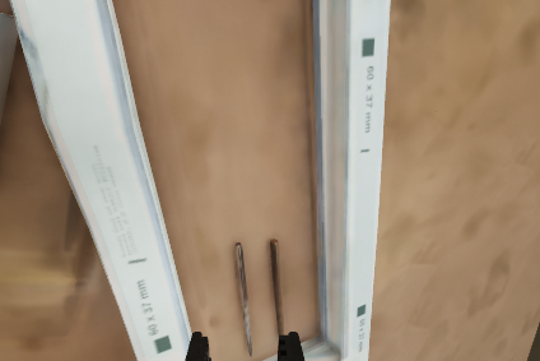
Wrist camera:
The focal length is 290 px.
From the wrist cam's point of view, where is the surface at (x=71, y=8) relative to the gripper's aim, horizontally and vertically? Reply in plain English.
Go 91 millimetres left and 124 millimetres up.
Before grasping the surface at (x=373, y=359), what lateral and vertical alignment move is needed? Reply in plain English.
188 millimetres right and 316 millimetres down.
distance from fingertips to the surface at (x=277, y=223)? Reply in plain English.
187 millimetres.
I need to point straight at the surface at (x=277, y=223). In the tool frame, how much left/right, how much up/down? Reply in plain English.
The gripper should go 30 millimetres right and 56 millimetres down.
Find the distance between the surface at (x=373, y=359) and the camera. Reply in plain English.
About 435 millimetres from the camera.
